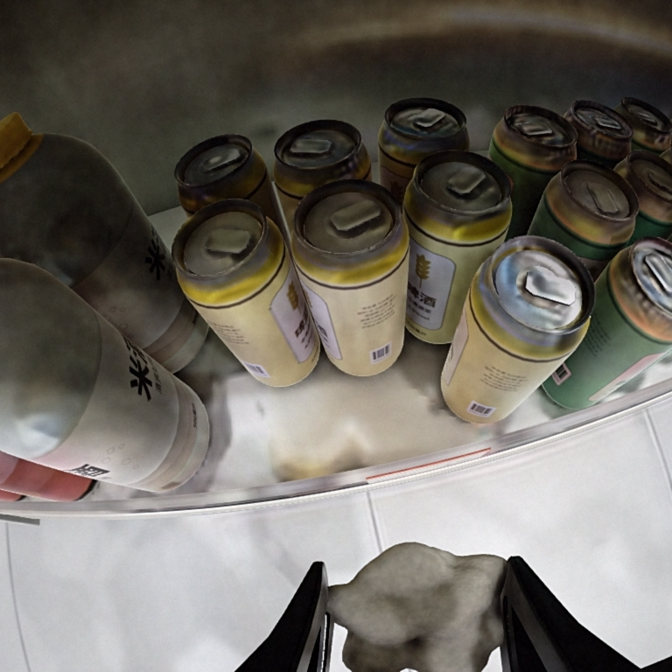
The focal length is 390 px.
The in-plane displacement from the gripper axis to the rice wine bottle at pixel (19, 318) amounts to 0.162 meters left and 0.069 meters up.
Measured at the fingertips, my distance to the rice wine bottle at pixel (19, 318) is 0.181 meters.
